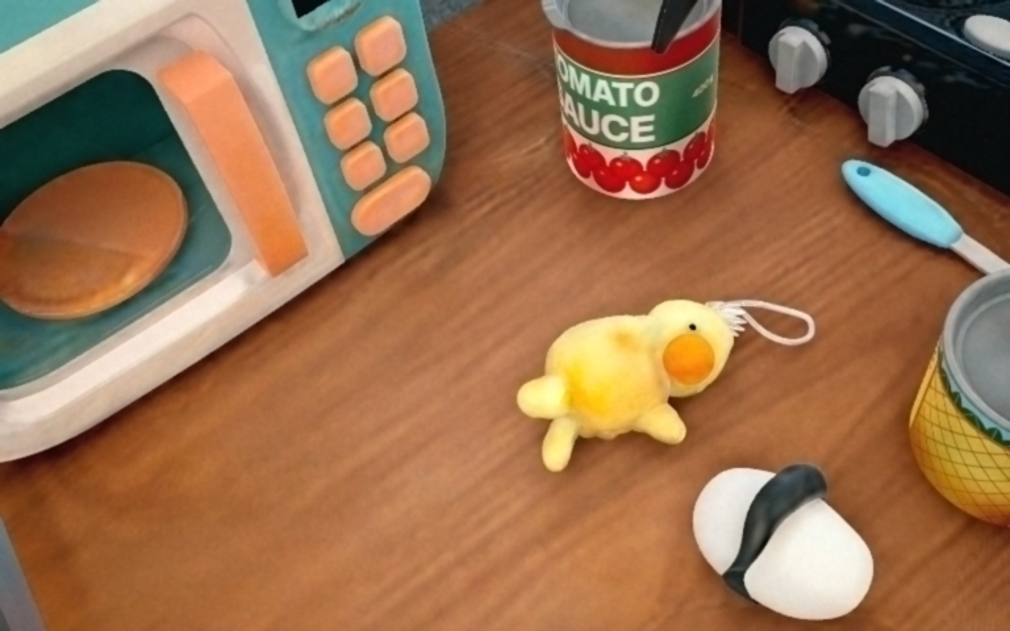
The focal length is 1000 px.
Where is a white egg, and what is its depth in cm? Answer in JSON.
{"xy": [752, 517], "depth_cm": 28.3}
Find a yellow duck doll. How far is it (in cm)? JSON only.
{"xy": [671, 347], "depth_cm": 33.5}
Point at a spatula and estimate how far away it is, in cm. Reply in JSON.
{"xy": [897, 195], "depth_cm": 39.2}
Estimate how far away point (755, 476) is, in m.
0.30
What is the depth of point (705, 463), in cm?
34.6
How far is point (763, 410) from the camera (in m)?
0.36
